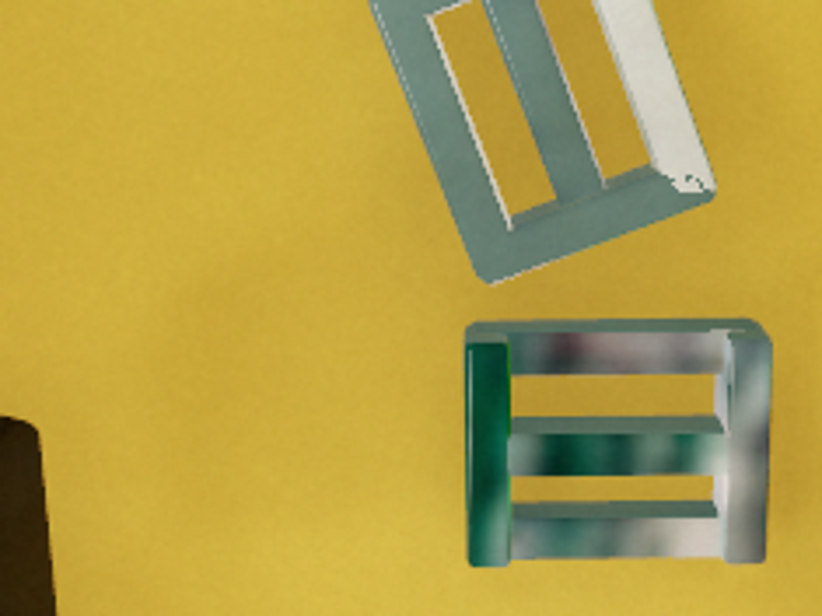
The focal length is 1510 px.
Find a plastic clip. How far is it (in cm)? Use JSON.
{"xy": [743, 467], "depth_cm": 9.8}
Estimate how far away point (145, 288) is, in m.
0.100
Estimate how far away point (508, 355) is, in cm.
9.6
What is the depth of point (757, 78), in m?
0.097
